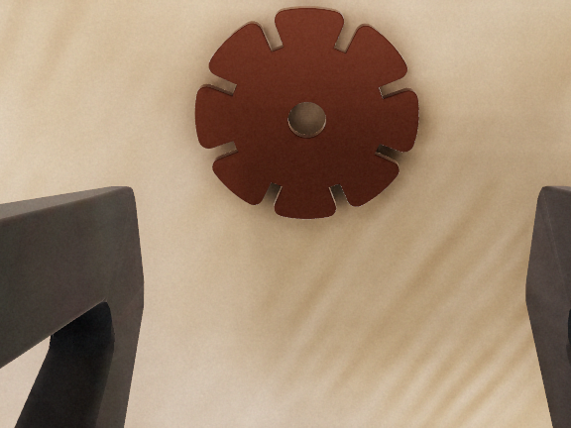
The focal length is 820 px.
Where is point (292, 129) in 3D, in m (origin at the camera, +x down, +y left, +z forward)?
(-0.013, -0.001, 0.124)

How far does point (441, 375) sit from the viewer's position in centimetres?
14.7

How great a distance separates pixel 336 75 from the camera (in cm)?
11.8

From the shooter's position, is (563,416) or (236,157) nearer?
(563,416)

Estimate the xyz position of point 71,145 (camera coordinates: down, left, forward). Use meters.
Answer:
(-0.011, 0.033, 0.127)

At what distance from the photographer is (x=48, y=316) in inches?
2.44

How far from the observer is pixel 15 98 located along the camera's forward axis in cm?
12.4

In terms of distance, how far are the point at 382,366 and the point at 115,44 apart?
71 mm

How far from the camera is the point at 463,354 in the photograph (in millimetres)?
144

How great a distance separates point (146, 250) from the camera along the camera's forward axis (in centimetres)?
13.6

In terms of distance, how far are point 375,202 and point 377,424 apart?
46 millimetres

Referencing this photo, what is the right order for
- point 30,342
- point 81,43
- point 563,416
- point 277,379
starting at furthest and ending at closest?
1. point 277,379
2. point 81,43
3. point 563,416
4. point 30,342

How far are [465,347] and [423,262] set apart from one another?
0.019 metres

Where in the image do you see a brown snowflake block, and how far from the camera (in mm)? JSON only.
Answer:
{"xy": [362, 106], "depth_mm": 120}

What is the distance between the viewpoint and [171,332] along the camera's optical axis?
143 millimetres

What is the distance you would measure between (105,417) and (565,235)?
47 mm

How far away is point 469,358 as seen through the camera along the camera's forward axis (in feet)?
0.474
